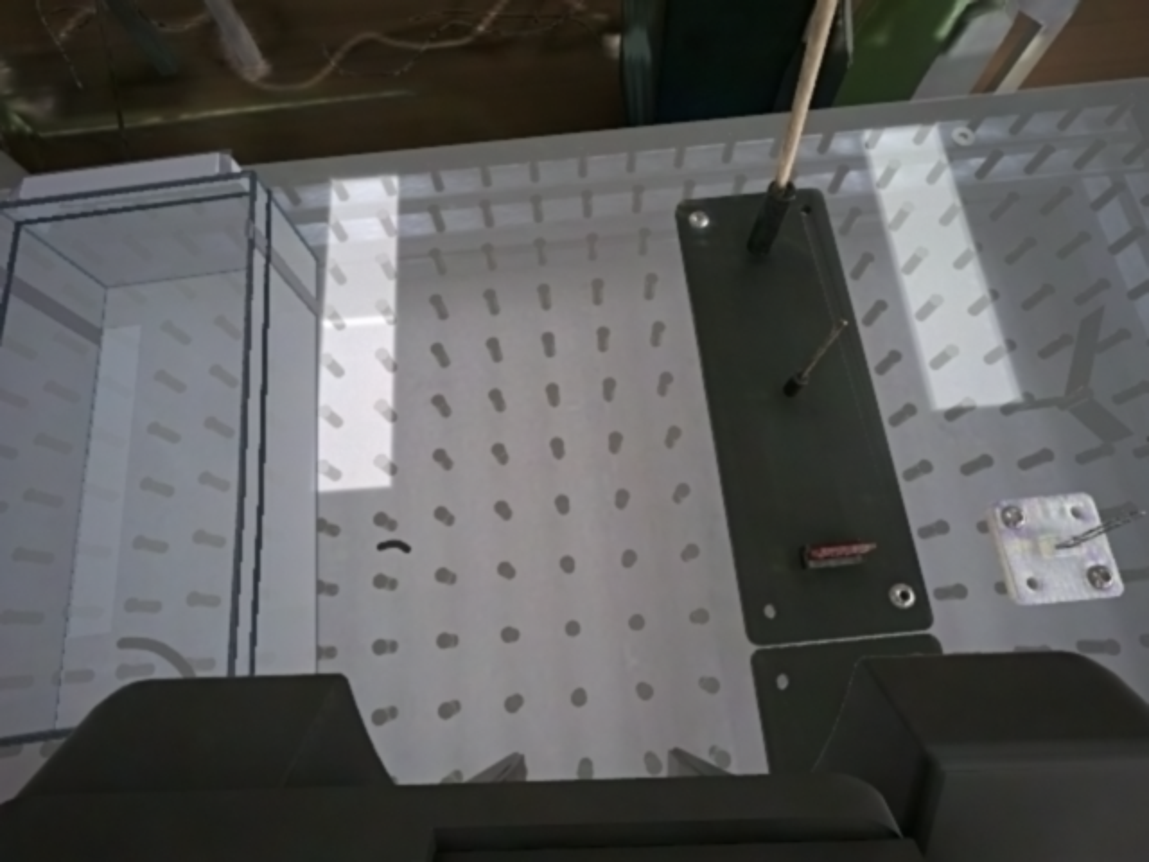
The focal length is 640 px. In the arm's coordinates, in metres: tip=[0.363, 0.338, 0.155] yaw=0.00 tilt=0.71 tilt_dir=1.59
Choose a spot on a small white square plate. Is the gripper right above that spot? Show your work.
Small white square plate: pixel (1029, 543)
Where the gripper would land: (596, 721)
Gap right in the image ≈ 0.169 m
Gap up in the image ≈ 0.059 m
Image right, in the arm's axes = (cos(yaw), sin(yaw)) = (cos(0.00), sin(0.00)) = (1.000, 0.000)
Image up, in the arm's axes = (-sin(yaw), cos(yaw)) = (0.000, 1.000)
Move = gap right × image right + gap up × image up = 0.169 × (1.000, 0.000) + 0.059 × (0.000, 1.000) = (0.169, 0.059) m
New position = tip + move = (0.363, 0.338) + (0.169, 0.059) = (0.532, 0.397) m
Distance to move = √(0.169² + 0.059²) = 0.179 m
Lined up (within 0.02 m)? 0.179 ≥ 0.02, so no
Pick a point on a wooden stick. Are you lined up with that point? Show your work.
Wooden stick: pixel (803, 96)
Where the gripper would land: (596, 721)
Gap right in the image ≈ 0.077 m
Gap up in the image ≈ 0.198 m
Image right, in the arm's axes = (cos(yaw), sin(yaw)) = (cos(0.00), sin(0.00)) = (1.000, 0.000)
Image up, in the arm's axes = (-sin(yaw), cos(yaw)) = (0.000, 1.000)
Move = gap right × image right + gap up × image up = 0.077 × (1.000, 0.000) + 0.198 × (0.000, 1.000) = (0.077, 0.198) m
New position = tip + move = (0.363, 0.338) + (0.077, 0.198) = (0.440, 0.536) m
Distance to move = √(0.077² + 0.198²) = 0.212 m
Lined up (within 0.02 m)? 0.212 ≥ 0.02, so no
